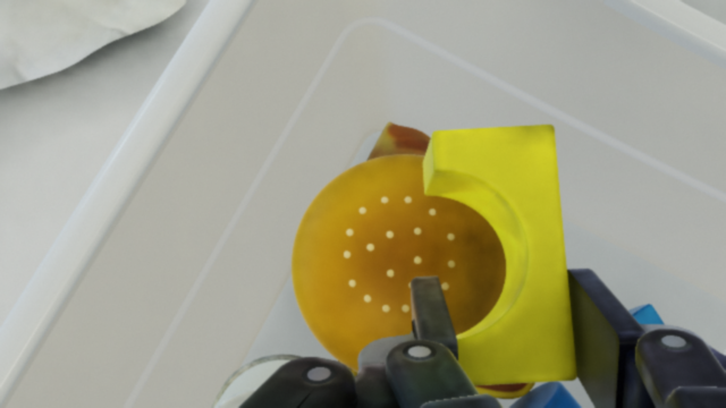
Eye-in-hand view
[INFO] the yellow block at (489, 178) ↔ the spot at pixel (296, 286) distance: 0.077 metres
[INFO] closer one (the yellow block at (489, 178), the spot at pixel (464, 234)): the yellow block at (489, 178)
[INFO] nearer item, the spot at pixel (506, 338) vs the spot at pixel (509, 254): the spot at pixel (506, 338)
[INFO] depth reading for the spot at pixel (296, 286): 0.213 metres
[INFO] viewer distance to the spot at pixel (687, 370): 0.113 metres
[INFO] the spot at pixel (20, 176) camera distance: 0.240 metres
